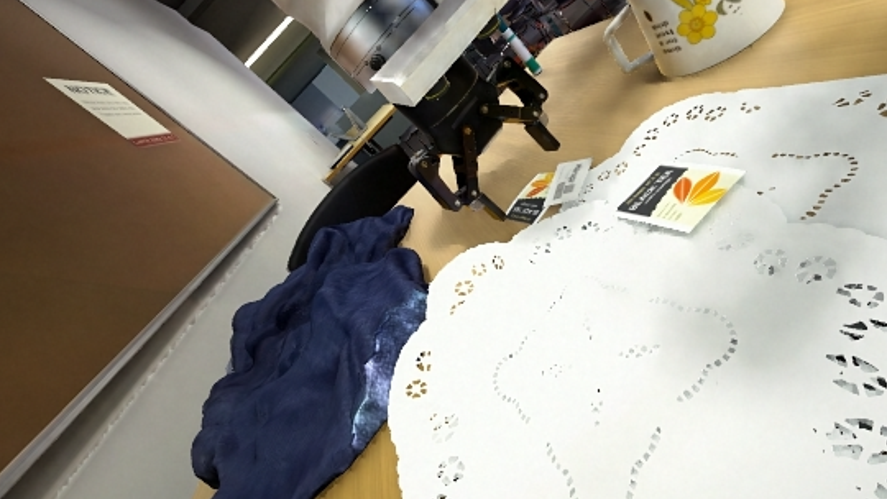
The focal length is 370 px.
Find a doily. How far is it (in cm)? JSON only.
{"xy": [697, 478], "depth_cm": 13.0}
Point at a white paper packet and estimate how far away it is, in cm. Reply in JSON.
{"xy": [577, 171], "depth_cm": 34.0}
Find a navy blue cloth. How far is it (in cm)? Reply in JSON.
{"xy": [293, 338], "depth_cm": 48.5}
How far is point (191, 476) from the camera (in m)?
0.546
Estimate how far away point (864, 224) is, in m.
0.156
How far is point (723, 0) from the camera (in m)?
0.281
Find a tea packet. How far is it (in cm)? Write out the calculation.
Location: (533, 207)
Endpoints: (518, 221), (555, 172)
Span in the image = sqrt((555 - 518)^2 + (221 - 172)^2) = 61 px
True span ≈ 6.4 cm
Depth = focal length * true span / span in the image = 370 * 6.4 / 61 = 38.8 cm
